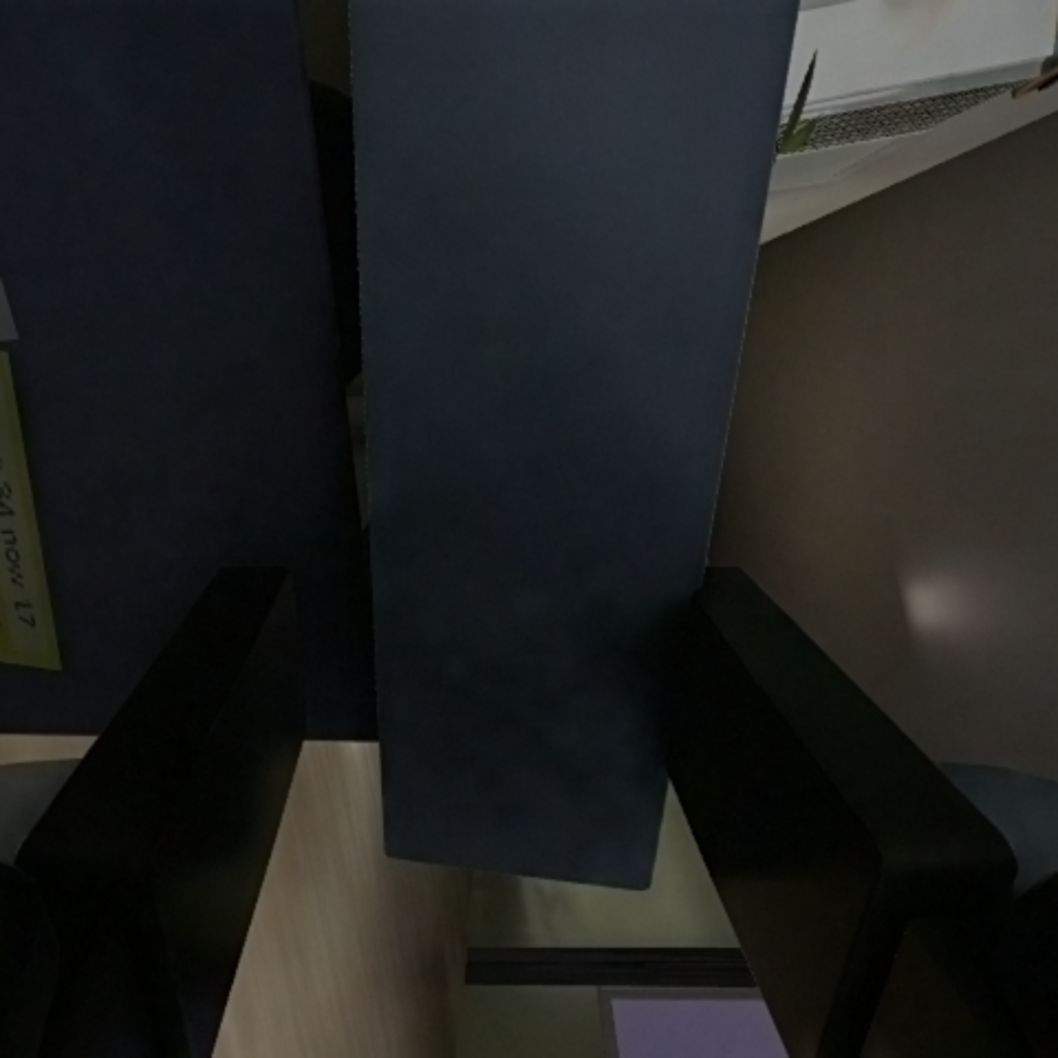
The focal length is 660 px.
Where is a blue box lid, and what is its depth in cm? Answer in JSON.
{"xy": [596, 146], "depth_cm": 4.9}
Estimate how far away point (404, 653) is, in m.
0.067
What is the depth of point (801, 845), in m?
0.042
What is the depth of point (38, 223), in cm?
7.1
